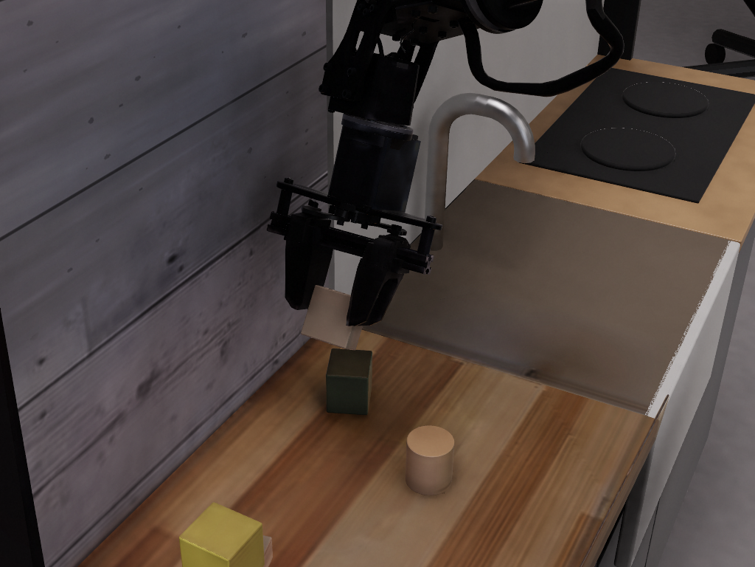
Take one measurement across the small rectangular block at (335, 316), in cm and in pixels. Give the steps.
Real size ≈ 2.9 cm
Endpoints: (327, 343), (343, 292)
Apparent size = √((343 - 327)² + (343 - 292)²) = 53 px
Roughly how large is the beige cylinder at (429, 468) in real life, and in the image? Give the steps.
Real size ≈ 4.1 cm
Endpoints: (428, 495), (431, 425)
Apparent size = √((431 - 428)² + (495 - 425)²) = 70 px
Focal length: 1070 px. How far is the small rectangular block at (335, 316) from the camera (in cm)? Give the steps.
Distance = focal length · real size / apparent size = 1070 · 2.9 / 53 = 58.5 cm
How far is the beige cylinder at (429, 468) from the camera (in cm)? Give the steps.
Distance = focal length · real size / apparent size = 1070 · 4.1 / 70 = 62.7 cm
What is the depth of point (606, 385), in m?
0.72
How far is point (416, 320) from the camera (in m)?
0.79
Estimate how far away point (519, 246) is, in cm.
87.8
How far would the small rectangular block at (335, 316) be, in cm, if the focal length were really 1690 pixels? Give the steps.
Distance = focal length · real size / apparent size = 1690 · 2.9 / 53 = 92.5 cm
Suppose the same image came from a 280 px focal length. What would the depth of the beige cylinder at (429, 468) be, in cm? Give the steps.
Distance = focal length · real size / apparent size = 280 · 4.1 / 70 = 16.4 cm
